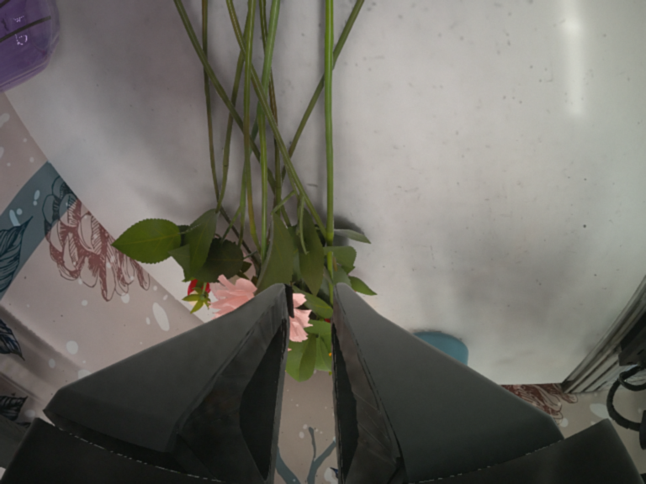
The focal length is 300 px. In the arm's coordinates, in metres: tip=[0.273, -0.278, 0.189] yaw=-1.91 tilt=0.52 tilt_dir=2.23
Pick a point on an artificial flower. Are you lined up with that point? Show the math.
Artificial flower: at (283, 255)
Spot straight below the gripper: (370, 136)
Offset right in the image ≈ -0.034 m
Offset up in the image ≈ -0.050 m
Image right, in the arm's axes = (cos(yaw), sin(yaw)) = (cos(-1.91), sin(-1.91)) = (-0.333, -0.943)
Image up, in the arm's axes = (-sin(yaw), cos(yaw)) = (0.943, -0.333)
Move = offset right × image right + offset up × image up = -0.034 × (-0.333, -0.943) + (-0.050) × (0.943, -0.333) = (-0.036, 0.049) m
Target = tip + move = (0.273, -0.278) + (-0.036, 0.049) = (0.237, -0.229) m
Length of the move = √((-0.036)² + 0.049²) = 0.061 m
Lined up (within 0.02 m)? 0.061 ≥ 0.02, so no
